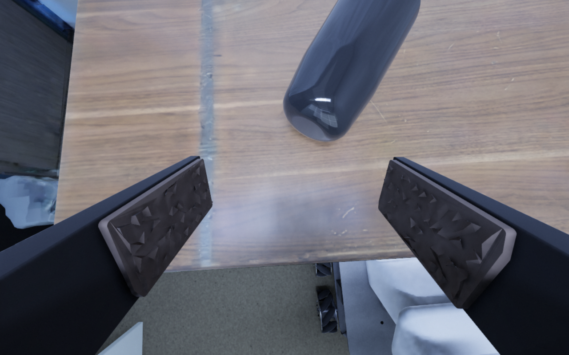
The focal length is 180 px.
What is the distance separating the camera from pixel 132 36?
28.1cm

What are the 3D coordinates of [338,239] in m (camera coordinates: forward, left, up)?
(0.234, -0.071, -0.081)

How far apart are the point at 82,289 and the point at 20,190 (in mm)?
1518

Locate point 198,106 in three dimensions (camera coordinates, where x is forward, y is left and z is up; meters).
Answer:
(0.263, 0.126, 0.105)

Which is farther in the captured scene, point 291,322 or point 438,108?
point 291,322

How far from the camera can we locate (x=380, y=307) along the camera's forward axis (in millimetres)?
749

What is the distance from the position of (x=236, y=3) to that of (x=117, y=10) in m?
0.194

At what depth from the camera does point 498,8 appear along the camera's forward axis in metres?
0.271

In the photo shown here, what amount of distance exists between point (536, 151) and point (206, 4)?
1.732 feet

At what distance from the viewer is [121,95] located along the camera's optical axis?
0.882ft

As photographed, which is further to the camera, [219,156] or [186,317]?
[186,317]

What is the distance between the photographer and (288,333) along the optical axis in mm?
1007

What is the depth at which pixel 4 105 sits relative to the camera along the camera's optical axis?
0.965 m

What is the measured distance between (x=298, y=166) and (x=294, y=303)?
107.6 cm

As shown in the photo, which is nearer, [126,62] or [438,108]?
[438,108]

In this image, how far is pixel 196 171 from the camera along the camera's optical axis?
0.072 meters

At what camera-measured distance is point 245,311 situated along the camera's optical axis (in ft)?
3.370

